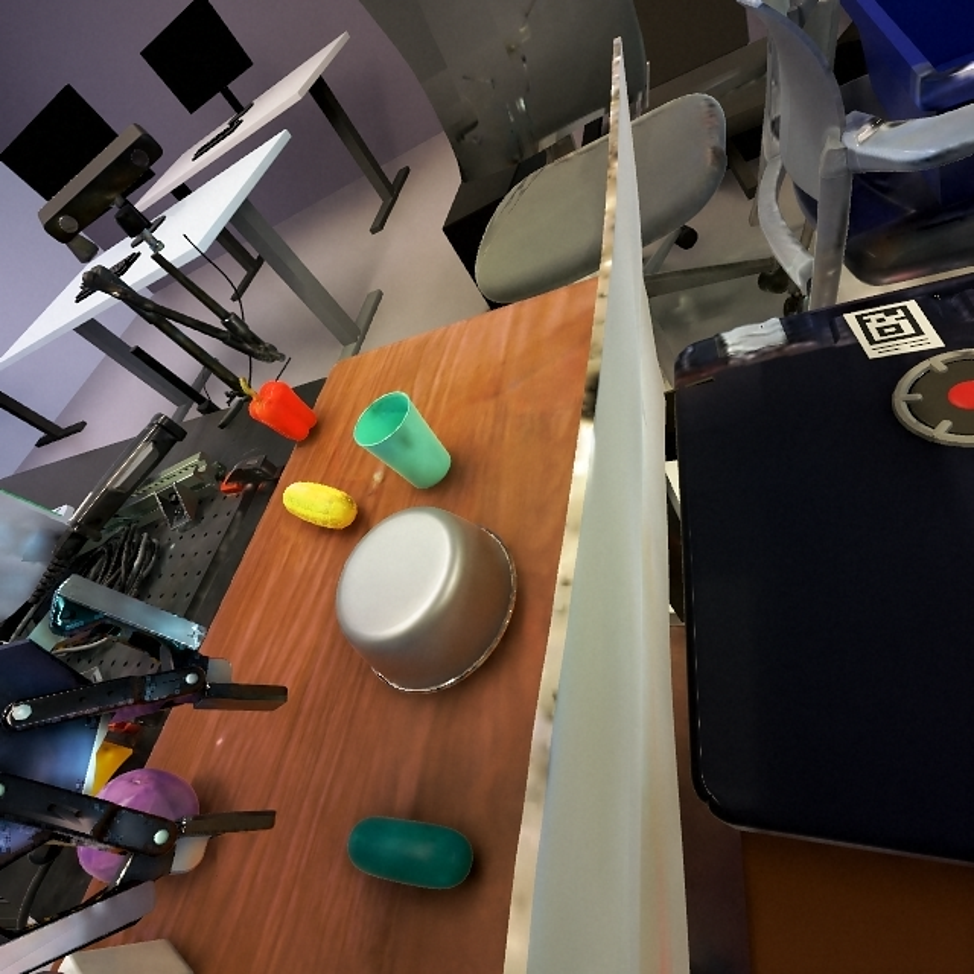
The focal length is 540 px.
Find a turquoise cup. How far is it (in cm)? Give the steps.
Location: (417, 449)
Opposite edges: (369, 406), (442, 479)
Size in the image = √((442 − 369)² + (479 − 406)²) = 103 px
Physical size ≈ 7.8 cm
Depth = focal length × physical size ÷ size in the image = 540 × 7.8 ÷ 103 = 40.9 cm
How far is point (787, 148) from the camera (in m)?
0.71
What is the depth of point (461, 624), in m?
0.30
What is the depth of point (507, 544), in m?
0.36
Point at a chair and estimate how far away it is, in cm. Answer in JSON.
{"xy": [866, 154], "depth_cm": 54.4}
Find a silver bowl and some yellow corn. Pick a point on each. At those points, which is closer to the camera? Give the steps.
Silver bowl: pixel (454, 588), depth ≈ 29.8 cm
Yellow corn: pixel (334, 512), depth ≈ 42.4 cm
Depths: 29.8 < 42.4
Closer: silver bowl
